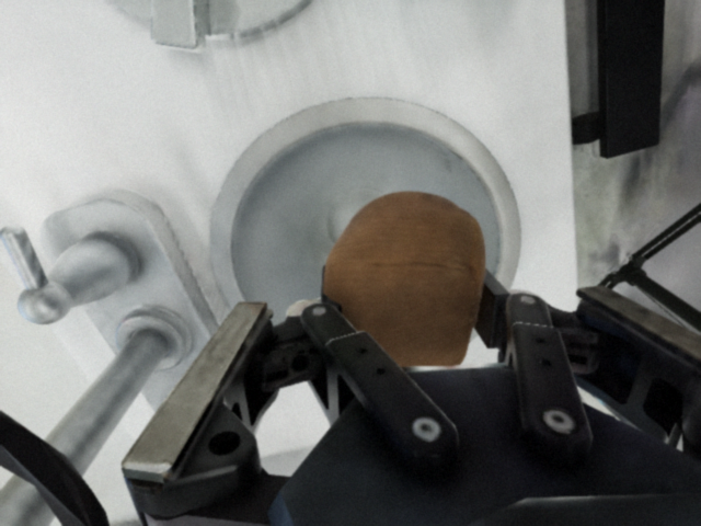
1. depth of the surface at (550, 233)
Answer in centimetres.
20.7 cm
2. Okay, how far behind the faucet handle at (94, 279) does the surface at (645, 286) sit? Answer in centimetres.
44.7 cm
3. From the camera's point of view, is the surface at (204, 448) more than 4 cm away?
yes
